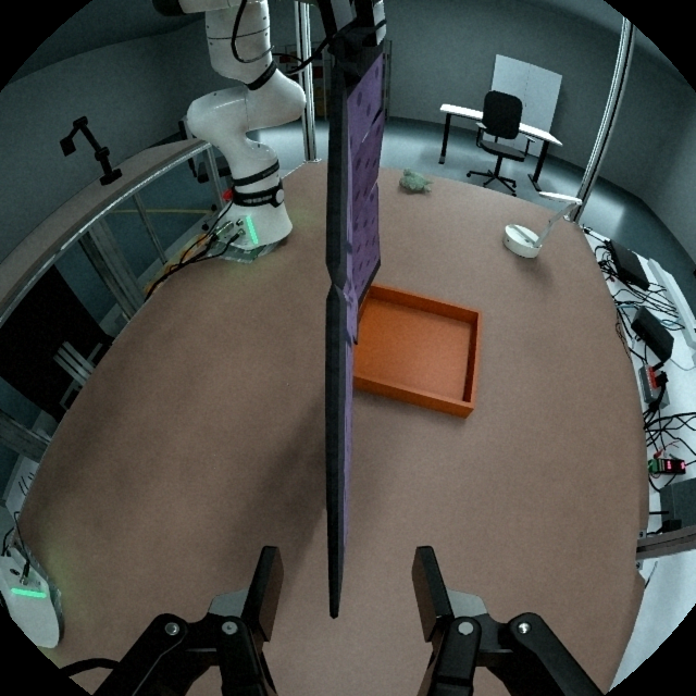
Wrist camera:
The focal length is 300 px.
Of the white desk lamp at (519,241) and the black rectangular panel at (37,340), the camera is farther from the black rectangular panel.
In this image, the depth of the dark rectangular box at (649,331) is roughly 51.7cm.
Measured from the camera, the spot at pixel (388,220) is 80.1cm away.
